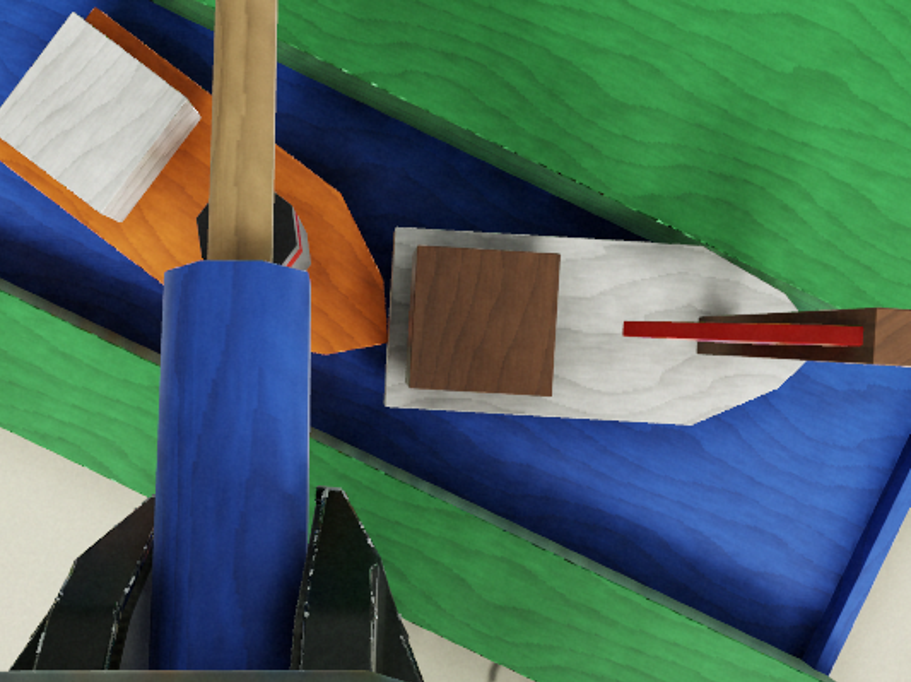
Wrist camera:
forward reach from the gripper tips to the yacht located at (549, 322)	5.9cm
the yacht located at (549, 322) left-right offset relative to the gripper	5.2cm right
